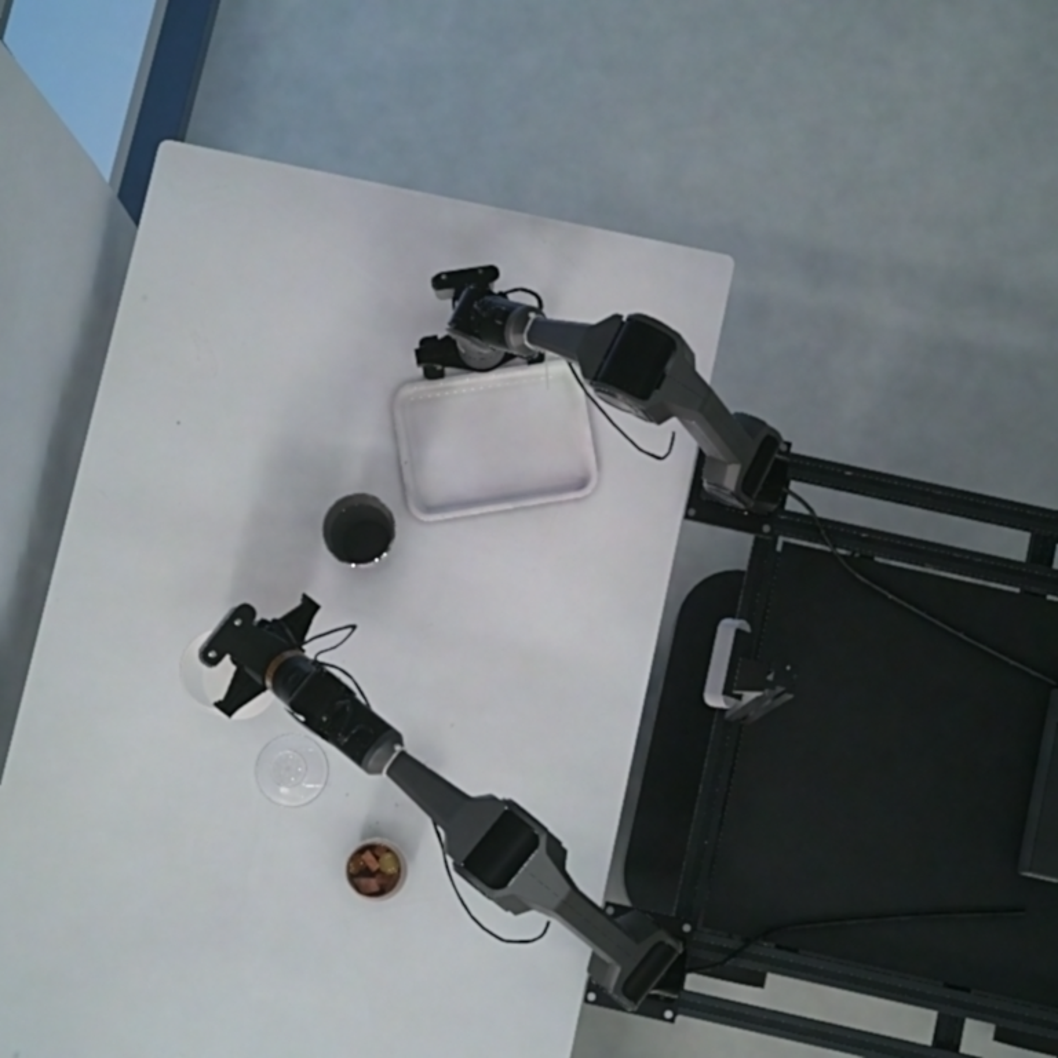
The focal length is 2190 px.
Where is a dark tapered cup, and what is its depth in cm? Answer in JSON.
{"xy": [365, 528], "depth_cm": 263.6}
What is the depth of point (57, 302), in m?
2.666
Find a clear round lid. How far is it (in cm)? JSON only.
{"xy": [301, 794], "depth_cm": 249.0}
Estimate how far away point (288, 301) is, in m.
2.765
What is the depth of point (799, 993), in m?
3.370
